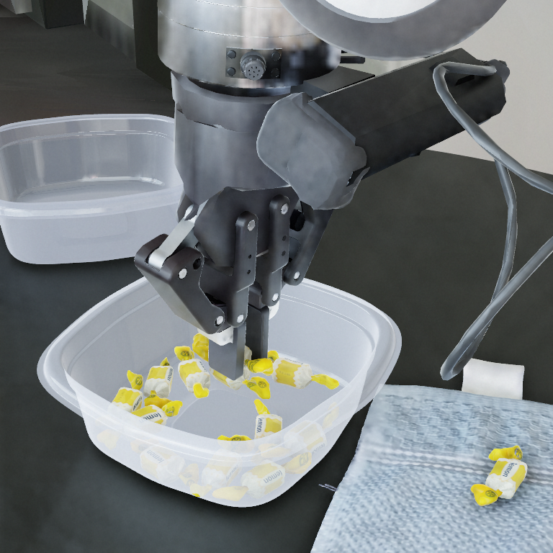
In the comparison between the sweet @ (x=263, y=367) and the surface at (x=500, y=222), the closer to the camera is the sweet @ (x=263, y=367).
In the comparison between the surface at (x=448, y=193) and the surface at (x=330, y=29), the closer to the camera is the surface at (x=330, y=29).
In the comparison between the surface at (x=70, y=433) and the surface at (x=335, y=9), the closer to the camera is the surface at (x=335, y=9).
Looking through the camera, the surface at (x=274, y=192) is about 22.1 inches away.
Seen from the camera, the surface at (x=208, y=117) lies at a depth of 19.9 inches.
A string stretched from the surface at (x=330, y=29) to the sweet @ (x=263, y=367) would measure 10.2 inches.
